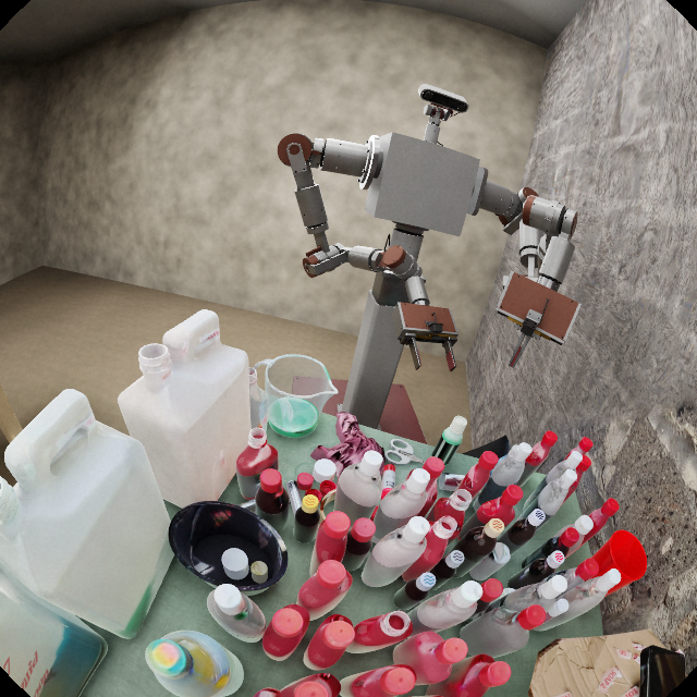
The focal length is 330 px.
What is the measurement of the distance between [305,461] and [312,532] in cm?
18.8

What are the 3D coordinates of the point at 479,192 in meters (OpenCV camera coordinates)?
(0.402, -0.479, 0.862)

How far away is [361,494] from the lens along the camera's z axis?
0.434 metres

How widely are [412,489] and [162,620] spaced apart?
413 millimetres

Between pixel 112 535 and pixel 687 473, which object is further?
pixel 687 473

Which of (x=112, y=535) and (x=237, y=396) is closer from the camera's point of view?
(x=112, y=535)

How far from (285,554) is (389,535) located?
0.465ft

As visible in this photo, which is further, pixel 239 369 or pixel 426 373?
pixel 426 373

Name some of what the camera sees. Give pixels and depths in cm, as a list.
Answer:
- open red bottle (366, 636): 26.5 cm
- white jerrycan (78, 537): 18.3 cm
- brown bottle (407, 596): 35.2 cm

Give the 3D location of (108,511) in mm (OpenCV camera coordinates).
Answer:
(-232, 157, 226)

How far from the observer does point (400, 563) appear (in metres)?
0.354

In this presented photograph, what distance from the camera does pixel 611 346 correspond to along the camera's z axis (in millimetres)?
700

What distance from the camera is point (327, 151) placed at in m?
0.792

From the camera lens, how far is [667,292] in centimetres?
48.1

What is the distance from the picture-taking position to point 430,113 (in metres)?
0.781

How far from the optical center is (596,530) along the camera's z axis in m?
0.408

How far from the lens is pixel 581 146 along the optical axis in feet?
3.199

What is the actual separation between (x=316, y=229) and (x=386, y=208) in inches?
9.54
